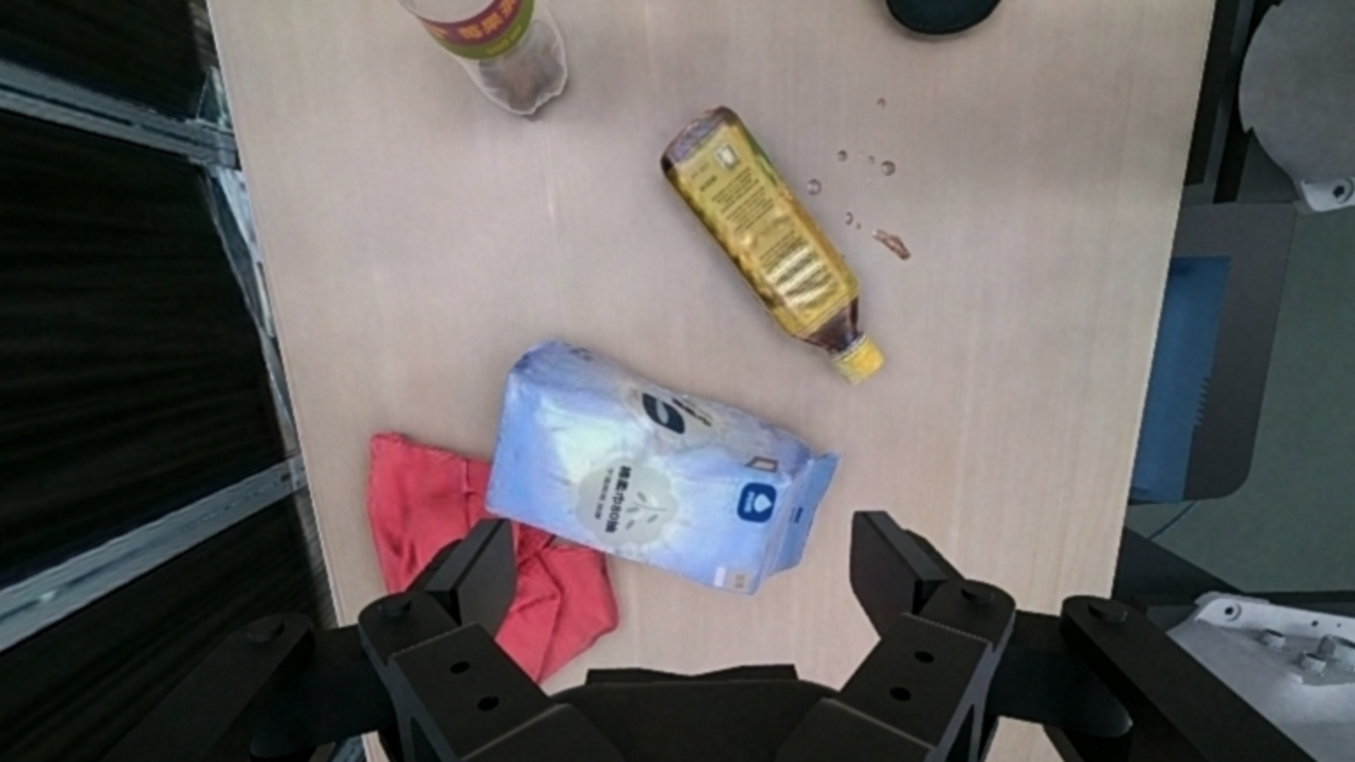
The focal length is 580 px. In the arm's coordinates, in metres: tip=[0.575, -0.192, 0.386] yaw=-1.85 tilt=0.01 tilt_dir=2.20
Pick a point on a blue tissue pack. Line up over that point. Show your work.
Blue tissue pack: at (594, 431)
Going straight down, the gripper lands at: (675, 362)
Offset right in the picture ≈ -0.057 m
Offset up in the picture ≈ -0.034 m
Picture right, in the arm's axes = (cos(yaw), sin(yaw)) = (cos(-1.85), sin(-1.85)) = (-0.276, -0.961)
Picture up, in the arm's axes = (-sin(yaw), cos(yaw)) = (0.961, -0.276)
Move = offset right * picture right + offset up * picture up = -0.057 * (-0.276, -0.961) + (-0.034) * (0.961, -0.276) = (-0.017, 0.064) m
New position = tip + move = (0.575, -0.192) + (-0.017, 0.064) = (0.558, -0.128) m
Distance to move = sqrt((-0.017)^2 + 0.064^2) = 0.066 m
Lined up before the move (within 0.02 m)? 0.066 >= 0.02, so no
